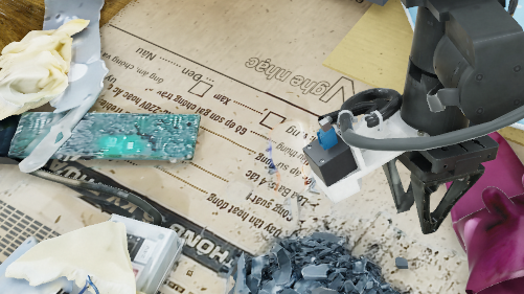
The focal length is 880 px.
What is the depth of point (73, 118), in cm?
99.4
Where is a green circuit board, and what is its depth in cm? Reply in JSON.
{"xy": [104, 141], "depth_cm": 97.5}
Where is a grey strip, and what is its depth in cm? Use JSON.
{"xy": [77, 98], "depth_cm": 100.5}
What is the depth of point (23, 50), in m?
1.053
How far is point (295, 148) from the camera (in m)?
0.966
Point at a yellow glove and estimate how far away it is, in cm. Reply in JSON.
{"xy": [61, 258], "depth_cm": 80.4}
